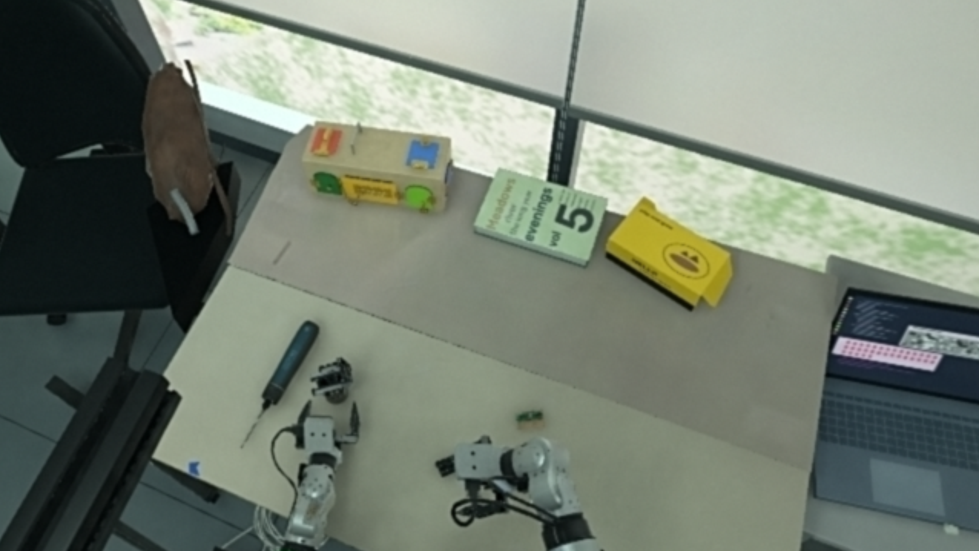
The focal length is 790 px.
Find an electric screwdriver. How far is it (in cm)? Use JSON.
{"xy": [283, 381], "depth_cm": 151.6}
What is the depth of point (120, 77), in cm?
208.2
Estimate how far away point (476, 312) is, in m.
1.606
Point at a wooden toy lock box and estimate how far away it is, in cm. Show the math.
Position in the image: (422, 180)
Endpoints: (304, 154), (451, 179)
Apparent size = √((451 - 304)² + (179 - 154)²) = 149 px
True size ≈ 32.1 cm
Distance from the camera = focal length · true size / apparent size = 790 · 32.1 / 149 = 170.2 cm
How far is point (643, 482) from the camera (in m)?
1.395
